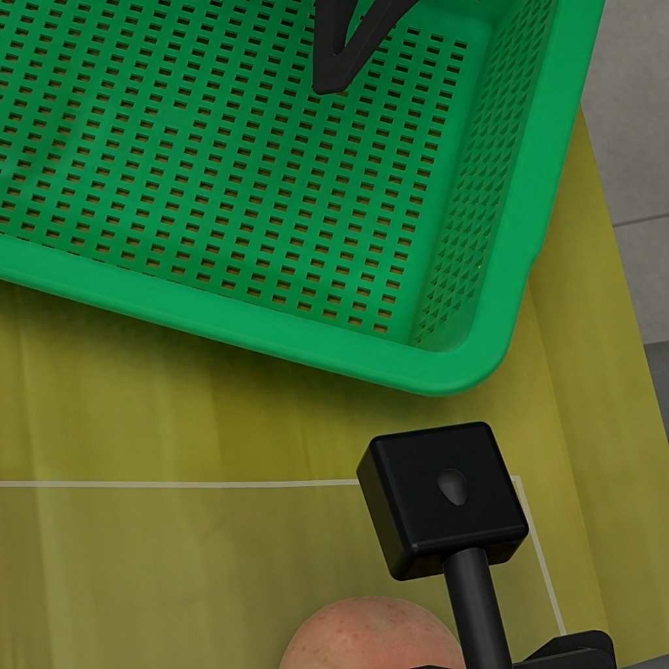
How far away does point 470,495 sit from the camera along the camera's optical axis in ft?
1.631

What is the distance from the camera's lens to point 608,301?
2.493ft

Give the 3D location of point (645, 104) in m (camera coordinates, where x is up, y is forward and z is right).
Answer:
(0.235, 1.663, 0.317)

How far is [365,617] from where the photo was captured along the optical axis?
0.628 m

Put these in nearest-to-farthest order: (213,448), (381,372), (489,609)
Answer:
(489,609) → (381,372) → (213,448)

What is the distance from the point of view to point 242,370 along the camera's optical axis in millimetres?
737

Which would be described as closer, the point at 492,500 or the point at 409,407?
the point at 492,500

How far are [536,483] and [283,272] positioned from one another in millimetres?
152

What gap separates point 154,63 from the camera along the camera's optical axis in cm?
78.9

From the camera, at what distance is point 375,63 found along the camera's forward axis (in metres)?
0.803

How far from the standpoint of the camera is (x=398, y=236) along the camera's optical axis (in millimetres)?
760

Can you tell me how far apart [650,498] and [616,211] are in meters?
0.922

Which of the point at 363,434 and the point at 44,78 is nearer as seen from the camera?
the point at 363,434

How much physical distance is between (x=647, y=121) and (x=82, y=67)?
978mm

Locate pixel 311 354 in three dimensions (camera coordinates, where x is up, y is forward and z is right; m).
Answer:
(-0.008, 0.625, -0.009)

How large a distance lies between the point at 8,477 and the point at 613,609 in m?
0.269

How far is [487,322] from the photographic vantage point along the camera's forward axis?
2.091 feet

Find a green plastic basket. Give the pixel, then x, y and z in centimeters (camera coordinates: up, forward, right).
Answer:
[520,107], at (9.7, 69.6, 7.9)
